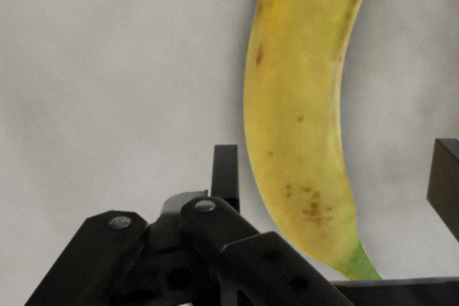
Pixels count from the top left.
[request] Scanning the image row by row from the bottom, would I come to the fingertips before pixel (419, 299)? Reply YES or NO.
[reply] NO
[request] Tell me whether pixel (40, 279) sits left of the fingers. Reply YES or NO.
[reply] YES
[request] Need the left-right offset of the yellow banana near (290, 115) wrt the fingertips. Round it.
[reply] left: 0.01 m
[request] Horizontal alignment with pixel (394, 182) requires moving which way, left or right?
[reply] right
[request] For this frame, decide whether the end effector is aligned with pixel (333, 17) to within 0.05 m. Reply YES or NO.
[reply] YES
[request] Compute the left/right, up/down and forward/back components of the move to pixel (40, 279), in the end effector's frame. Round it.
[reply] left: 0.13 m, down: 0.10 m and forward: 0.07 m
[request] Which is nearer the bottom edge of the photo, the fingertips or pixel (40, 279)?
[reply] pixel (40, 279)
